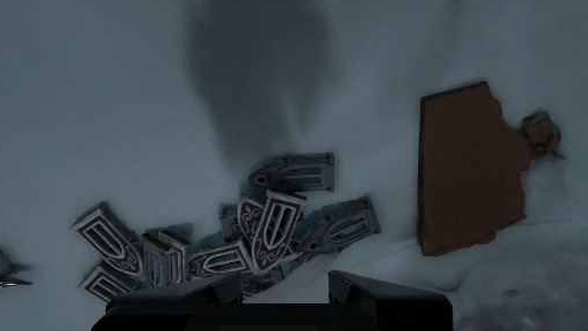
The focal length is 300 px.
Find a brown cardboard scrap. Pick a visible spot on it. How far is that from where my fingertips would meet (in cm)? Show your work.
Where the fingertips would meet: at (287, 288), depth ~ 15.1 cm
Brown cardboard scrap: at (453, 158), depth ~ 27.3 cm
Forward = object depth - fingertip depth = 27.3 - 15.1 = 12.2 cm
Right of the fingertips ~ 14.9 cm
Down from the fingertips ~ -5.2 cm
Straight-line distance = sqrt(forward**2 + right**2 + down**2) = sqrt(12.2**2 + 14.9**2 + (-5.2)**2) = 19.9 cm
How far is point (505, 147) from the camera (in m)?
0.272
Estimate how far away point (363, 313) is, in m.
0.074
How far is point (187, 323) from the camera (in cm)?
7.0
